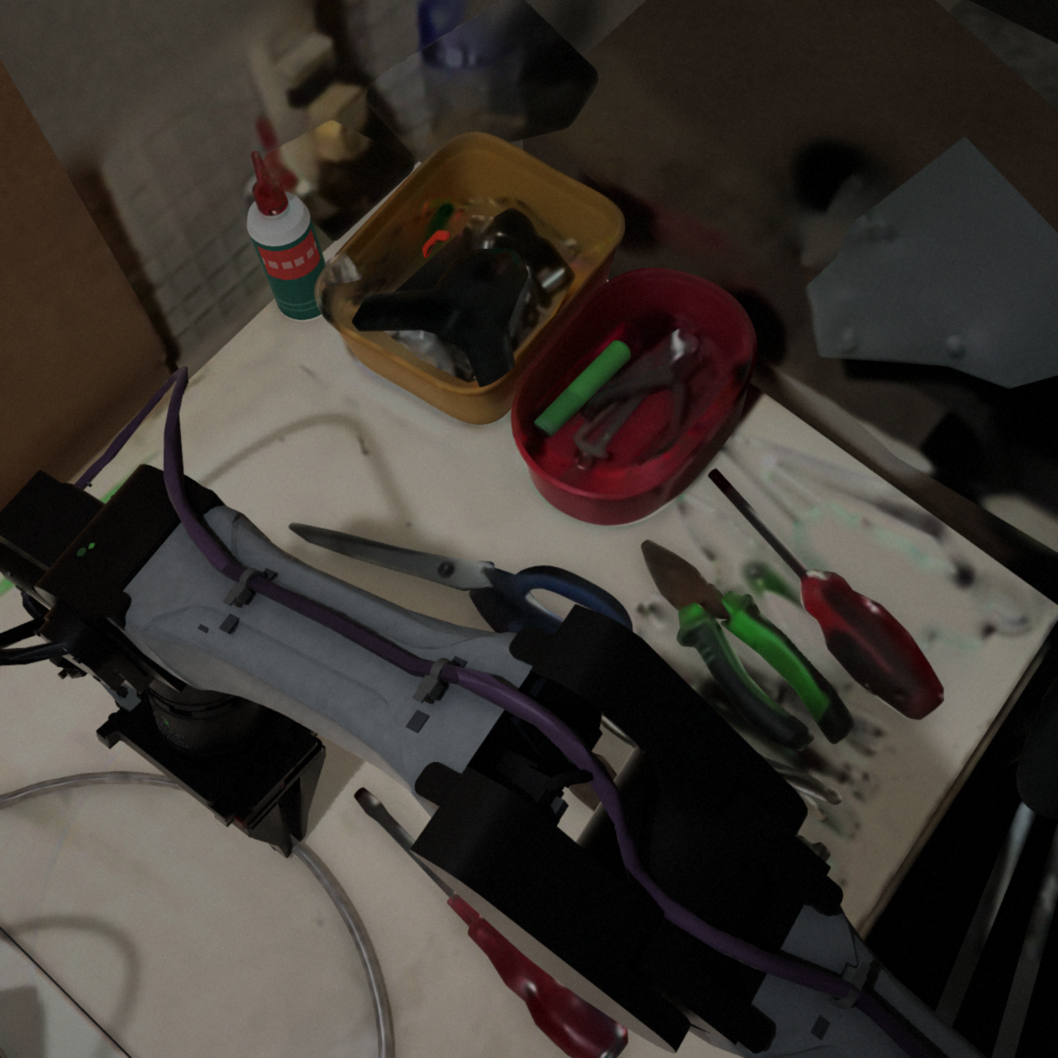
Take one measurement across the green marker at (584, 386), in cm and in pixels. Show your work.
Real size ≈ 8.4 cm
Edge pixels: (540, 431), (626, 345)
Size in the image = sqrt((626 - 540)^2 + (431 - 345)^2) = 122 px
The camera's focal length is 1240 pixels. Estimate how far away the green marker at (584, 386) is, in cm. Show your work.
Distance = focal length * real size / size in the image = 1240 * 8.4 / 122 = 85.4 cm
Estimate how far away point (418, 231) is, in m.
0.881
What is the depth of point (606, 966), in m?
0.370
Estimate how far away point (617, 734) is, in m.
0.726
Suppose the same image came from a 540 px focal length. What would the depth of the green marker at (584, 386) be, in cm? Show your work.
Distance = focal length * real size / size in the image = 540 * 8.4 / 122 = 37.2 cm
